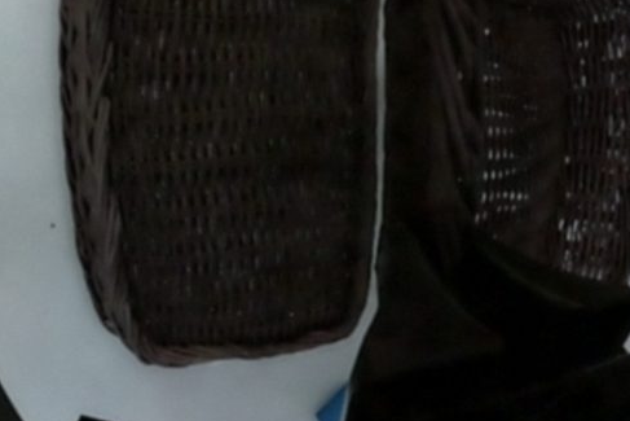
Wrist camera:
Q: Based on the wrist camera image, which vertical direction must the end effector shift to point directly at the dark brown basket at (274, 337)? Use a full sentence.
A: In this camera frame, the fingers aim at the dark brown basket at (274, 337) once they move down.
Q: How far is the dark brown basket at (274, 337) beyond where the jaws currently end, along the gripper axis? Use a full sentence.
A: The forward distance from the fingertips along the tool axis to the dark brown basket at (274, 337) is 3.9 cm.
Q: From the wrist camera view, is the dark brown basket at (274, 337) on the gripper's left side?
A: Yes.
